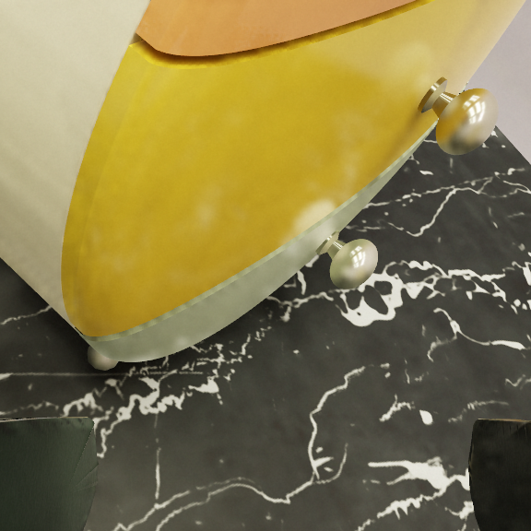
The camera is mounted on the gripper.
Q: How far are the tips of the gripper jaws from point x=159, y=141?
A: ~4.9 cm.
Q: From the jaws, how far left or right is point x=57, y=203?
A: 4.4 cm left.
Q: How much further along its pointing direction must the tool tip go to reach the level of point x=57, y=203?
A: ~4.2 cm.
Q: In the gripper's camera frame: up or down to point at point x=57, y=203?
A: Up.
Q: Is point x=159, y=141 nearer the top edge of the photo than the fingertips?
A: Yes.
